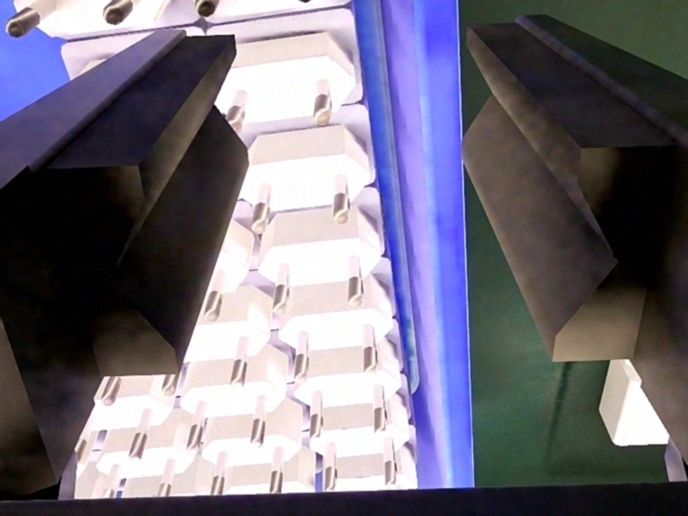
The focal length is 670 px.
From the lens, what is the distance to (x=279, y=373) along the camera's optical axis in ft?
0.719

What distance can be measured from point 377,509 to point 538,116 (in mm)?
51

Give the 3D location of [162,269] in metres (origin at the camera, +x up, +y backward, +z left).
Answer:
(-0.001, -0.068, 0.018)

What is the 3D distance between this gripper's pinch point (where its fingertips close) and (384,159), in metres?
0.128

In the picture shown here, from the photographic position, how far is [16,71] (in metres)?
0.214

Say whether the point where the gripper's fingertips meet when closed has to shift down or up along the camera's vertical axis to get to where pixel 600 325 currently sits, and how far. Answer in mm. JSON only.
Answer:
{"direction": "down", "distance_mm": 32}

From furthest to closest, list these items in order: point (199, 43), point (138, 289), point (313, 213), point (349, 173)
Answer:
point (313, 213) > point (349, 173) > point (199, 43) > point (138, 289)

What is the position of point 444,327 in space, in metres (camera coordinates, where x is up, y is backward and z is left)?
(-0.020, -0.194, -0.029)

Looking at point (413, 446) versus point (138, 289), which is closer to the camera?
point (138, 289)

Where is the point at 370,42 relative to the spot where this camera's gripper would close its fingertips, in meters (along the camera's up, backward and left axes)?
(0.042, -0.104, -0.007)

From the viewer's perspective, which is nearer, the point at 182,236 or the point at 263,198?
the point at 182,236

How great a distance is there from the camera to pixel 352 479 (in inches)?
9.40

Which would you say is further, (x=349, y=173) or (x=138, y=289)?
(x=349, y=173)

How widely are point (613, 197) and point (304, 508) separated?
0.140 ft

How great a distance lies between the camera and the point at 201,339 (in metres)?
0.200

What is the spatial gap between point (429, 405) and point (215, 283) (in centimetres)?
11.5

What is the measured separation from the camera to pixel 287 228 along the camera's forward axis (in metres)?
0.189

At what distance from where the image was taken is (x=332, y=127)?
0.591 feet

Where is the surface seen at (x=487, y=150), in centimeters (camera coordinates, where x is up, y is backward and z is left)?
(1.5, -9.7, -2.1)

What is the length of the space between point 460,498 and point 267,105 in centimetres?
14.5

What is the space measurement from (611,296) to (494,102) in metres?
0.052

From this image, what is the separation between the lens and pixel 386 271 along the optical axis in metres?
0.209

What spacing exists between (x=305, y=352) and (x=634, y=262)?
0.461 ft

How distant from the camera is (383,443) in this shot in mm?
224

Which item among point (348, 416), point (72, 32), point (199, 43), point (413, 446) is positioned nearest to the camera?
point (199, 43)

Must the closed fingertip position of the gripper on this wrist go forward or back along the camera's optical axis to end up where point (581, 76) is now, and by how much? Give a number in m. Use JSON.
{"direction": "back", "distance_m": 0.035}

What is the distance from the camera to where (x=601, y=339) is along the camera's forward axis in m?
0.062
